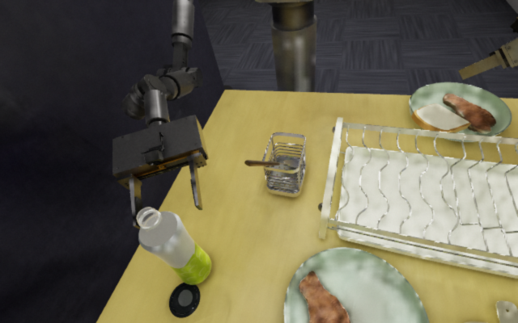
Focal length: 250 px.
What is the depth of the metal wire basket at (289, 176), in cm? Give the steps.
Real size ≈ 13.9 cm
Opposite edges: (284, 132), (284, 195)
Apparent size = 195 − 132 = 63 px
Depth = focal length × real size ÷ apparent size = 250 × 13.9 ÷ 63 = 55.2 cm
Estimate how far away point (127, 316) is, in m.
0.453
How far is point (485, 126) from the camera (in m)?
0.583
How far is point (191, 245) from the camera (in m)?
0.404
